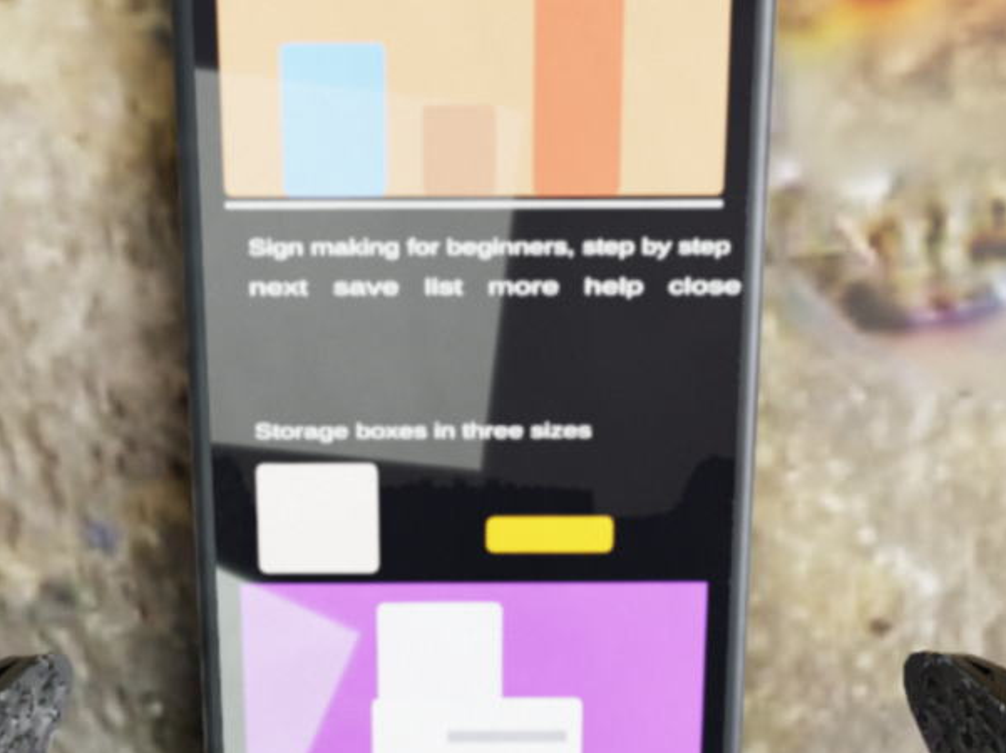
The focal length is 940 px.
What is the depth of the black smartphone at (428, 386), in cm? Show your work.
Real span ≈ 8.1 cm
Edges: (187, 386), (757, 386)
Span in the image = 757 - 187 = 570 px
Distance from the camera = focal length × real span / span in the image = 940 × 8.1 / 570 = 13.4 cm
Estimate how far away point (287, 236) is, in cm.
12.9
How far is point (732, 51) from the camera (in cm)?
12.6
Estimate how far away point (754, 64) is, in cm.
12.6
